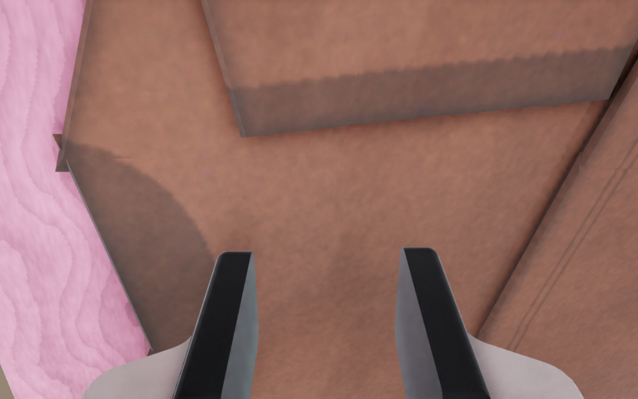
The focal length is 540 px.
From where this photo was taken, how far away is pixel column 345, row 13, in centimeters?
roughly 11.5 centimeters
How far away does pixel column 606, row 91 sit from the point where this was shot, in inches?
roughly 5.7 inches
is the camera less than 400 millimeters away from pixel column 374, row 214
yes
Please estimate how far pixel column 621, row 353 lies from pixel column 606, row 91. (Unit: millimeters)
roughly 156 millimeters
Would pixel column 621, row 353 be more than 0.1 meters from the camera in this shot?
yes
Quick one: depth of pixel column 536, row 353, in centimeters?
roughly 23.0 centimeters
